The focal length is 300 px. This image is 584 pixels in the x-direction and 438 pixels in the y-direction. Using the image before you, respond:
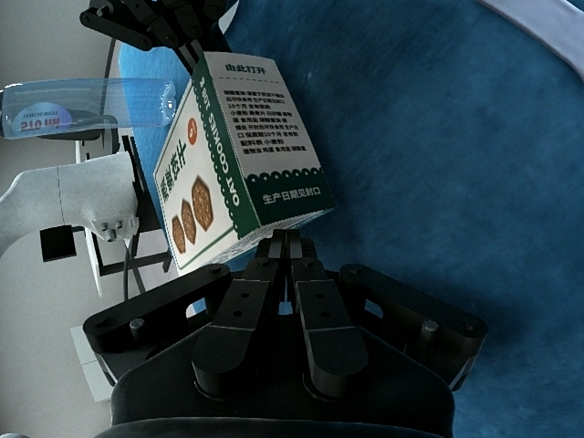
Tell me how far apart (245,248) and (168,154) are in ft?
0.30

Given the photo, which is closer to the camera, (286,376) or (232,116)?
(286,376)

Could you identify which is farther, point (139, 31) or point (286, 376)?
point (139, 31)

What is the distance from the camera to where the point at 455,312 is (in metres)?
0.08

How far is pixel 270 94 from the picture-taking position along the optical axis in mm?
149

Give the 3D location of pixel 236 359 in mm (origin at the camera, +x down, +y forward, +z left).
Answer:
(29, 56, 12)

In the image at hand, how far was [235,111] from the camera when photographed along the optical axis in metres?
0.13

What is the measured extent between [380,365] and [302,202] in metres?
0.09

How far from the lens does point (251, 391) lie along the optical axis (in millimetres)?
58

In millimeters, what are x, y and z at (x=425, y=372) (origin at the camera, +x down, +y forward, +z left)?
(37, 60, -32)

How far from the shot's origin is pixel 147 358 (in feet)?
0.24

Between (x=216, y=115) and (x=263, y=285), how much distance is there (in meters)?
0.09

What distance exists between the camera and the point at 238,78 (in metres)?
0.14

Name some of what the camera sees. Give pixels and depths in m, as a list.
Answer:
- clear water bottle (19,109): 0.185 m
- cookie box (211,156): 0.144 m

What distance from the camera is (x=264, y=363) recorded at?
0.07 meters

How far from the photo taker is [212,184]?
14.8 cm

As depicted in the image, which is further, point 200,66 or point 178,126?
point 178,126

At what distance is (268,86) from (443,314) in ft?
0.45
